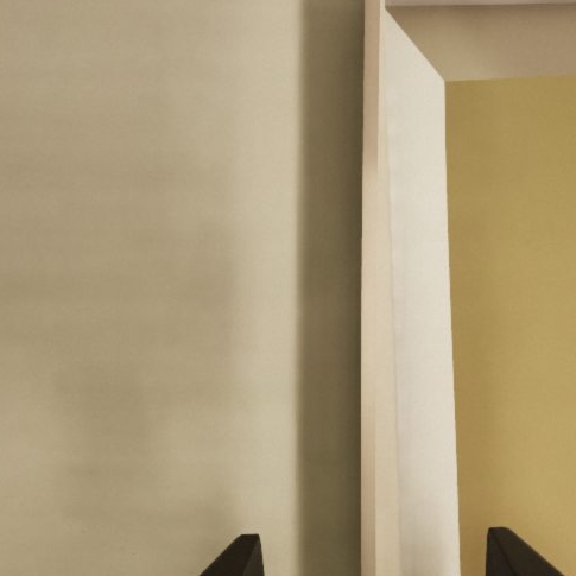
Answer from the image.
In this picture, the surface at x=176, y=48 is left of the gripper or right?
Left.
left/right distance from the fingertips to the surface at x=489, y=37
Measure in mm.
Right by 22 mm.
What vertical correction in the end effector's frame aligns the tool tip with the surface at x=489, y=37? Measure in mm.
Up by 70 mm.
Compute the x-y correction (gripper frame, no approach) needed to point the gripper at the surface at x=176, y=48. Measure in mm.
Left by 37 mm, then up by 68 mm.
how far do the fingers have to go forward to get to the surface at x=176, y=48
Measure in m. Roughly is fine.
0.07 m.
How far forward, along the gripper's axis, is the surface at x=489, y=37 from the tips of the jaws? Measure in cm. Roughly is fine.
6 cm.
